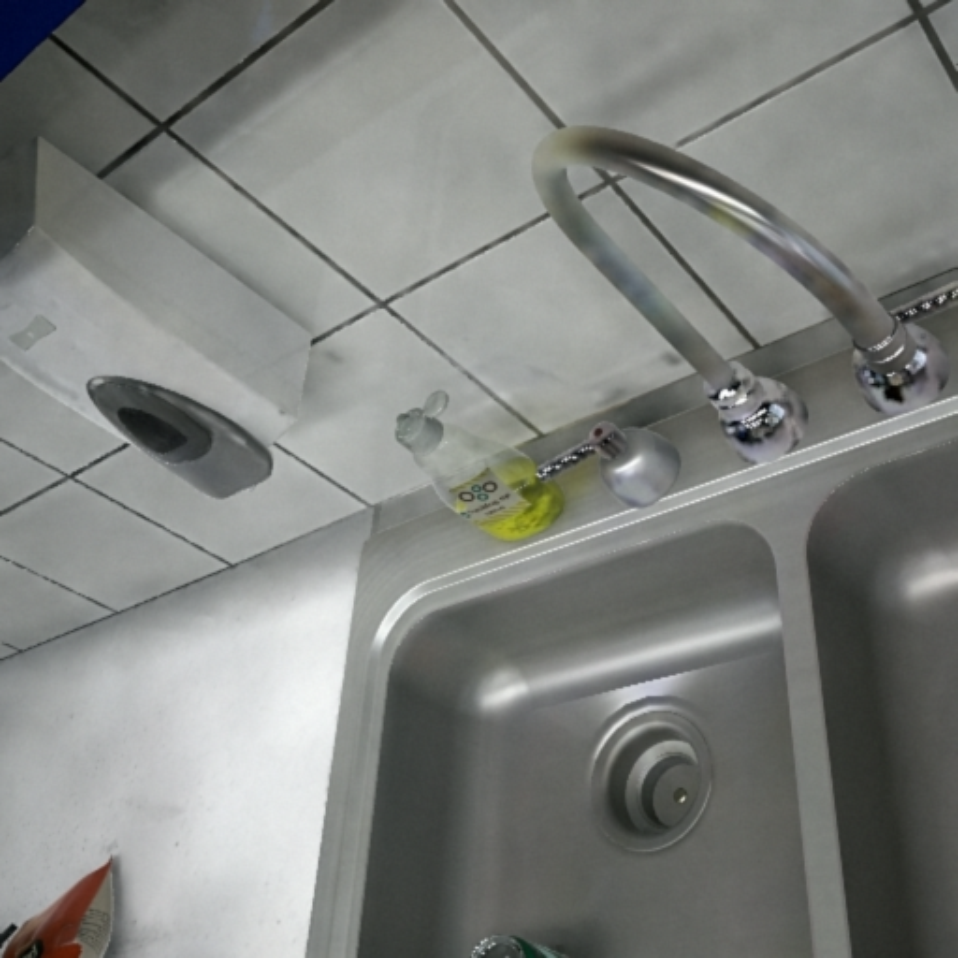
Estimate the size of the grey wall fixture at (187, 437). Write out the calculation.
Actual span ≈ 14.0 cm
Edges: (95, 376), (258, 484)
Span in pixels = √((258 - 95)² + (484 - 376)²) = 196 px
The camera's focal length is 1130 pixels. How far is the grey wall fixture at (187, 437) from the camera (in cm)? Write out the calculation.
Distance from the camera = focal length · actual span / span in pixels = 1130 · 14.0 / 196 = 80.7 cm
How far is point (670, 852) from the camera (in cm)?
85.2
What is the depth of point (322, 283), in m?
0.826
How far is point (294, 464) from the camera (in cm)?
102.6
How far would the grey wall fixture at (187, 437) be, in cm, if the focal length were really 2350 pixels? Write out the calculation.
Distance from the camera = focal length · actual span / span in pixels = 2350 · 14.0 / 196 = 167.9 cm
